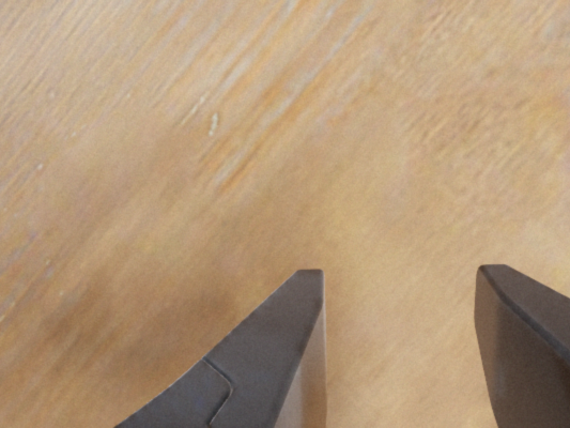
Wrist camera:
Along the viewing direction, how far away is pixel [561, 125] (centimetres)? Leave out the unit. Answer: 15.9
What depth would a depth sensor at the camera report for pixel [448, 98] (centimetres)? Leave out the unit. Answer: 16.4
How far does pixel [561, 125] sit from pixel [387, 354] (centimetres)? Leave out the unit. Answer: 6.4
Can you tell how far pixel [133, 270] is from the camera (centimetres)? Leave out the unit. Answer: 18.1
